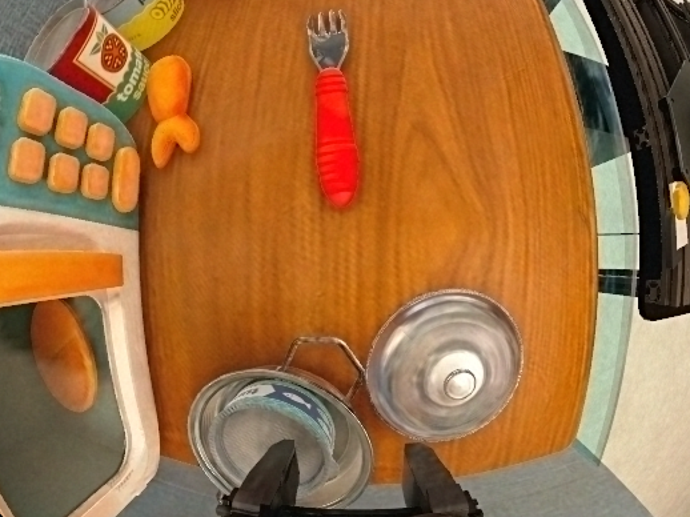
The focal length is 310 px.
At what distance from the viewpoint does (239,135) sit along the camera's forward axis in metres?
0.167

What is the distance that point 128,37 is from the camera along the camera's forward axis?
0.152 m

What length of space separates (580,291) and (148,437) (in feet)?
0.951

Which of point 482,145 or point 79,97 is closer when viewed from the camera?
point 79,97

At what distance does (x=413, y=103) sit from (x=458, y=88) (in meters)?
0.032

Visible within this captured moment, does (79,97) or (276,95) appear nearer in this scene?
(79,97)

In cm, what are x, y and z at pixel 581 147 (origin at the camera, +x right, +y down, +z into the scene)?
(15.9, -7.4, 15.6)

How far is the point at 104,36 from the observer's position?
0.364 ft

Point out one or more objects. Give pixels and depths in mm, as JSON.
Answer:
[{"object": "red handled fork", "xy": [333, 48], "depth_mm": 160}, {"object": "silver pot lid", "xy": [414, 375], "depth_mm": 149}, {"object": "orange toy", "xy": [171, 119], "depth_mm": 157}]

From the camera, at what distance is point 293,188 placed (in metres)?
0.165

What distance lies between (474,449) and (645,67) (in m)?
0.347

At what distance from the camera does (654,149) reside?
0.515ft

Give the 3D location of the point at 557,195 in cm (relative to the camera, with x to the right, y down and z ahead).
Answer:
(13.2, -3.8, 15.7)

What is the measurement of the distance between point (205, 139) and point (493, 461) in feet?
0.914

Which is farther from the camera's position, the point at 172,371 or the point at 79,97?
the point at 172,371

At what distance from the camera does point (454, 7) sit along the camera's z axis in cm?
16.0

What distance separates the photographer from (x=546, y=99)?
0.157 metres

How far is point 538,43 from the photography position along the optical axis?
6.18 inches
